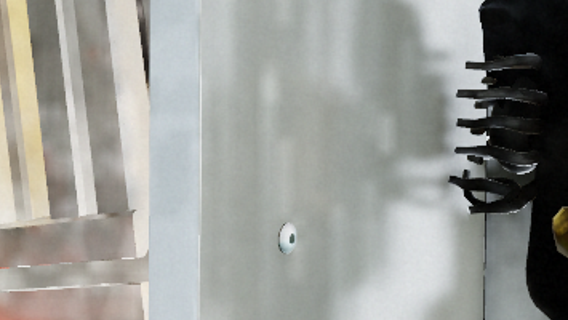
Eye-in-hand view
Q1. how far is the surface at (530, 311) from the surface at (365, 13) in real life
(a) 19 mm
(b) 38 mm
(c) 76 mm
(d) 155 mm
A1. d

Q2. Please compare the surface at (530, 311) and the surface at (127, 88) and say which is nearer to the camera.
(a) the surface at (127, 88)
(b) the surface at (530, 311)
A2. a

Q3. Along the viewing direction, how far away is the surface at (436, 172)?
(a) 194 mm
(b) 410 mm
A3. b

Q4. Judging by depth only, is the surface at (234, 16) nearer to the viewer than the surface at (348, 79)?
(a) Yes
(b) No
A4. a

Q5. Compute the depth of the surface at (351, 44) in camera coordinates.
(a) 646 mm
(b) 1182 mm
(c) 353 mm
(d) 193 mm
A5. c

